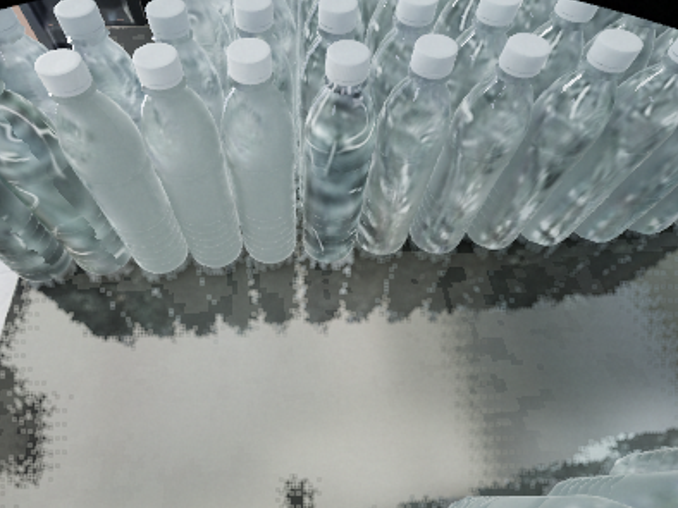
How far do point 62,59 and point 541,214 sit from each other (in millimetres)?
436

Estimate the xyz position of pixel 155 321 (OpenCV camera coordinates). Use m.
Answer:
(-0.187, 0.070, 0.368)

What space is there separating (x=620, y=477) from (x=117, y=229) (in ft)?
1.42

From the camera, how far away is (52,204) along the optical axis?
299mm

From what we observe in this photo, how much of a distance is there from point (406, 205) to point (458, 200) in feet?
0.15

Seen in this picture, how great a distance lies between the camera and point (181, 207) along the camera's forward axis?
12.87 inches

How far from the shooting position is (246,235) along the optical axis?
15.02 inches

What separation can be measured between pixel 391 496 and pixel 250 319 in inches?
8.06

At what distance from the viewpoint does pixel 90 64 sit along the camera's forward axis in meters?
0.29

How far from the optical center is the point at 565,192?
40.4 cm

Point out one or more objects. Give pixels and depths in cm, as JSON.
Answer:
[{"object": "water bottle", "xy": [272, 136], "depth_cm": 28.8}]

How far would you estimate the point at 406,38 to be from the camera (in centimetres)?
32.9

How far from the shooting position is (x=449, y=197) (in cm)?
37.2

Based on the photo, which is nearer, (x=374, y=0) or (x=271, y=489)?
(x=271, y=489)

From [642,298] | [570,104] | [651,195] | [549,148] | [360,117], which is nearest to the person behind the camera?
[360,117]

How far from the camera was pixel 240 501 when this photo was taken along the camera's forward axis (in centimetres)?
28.6

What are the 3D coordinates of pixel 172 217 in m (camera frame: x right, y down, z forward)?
(-0.162, -0.031, 0.364)

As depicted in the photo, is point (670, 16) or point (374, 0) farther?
point (374, 0)
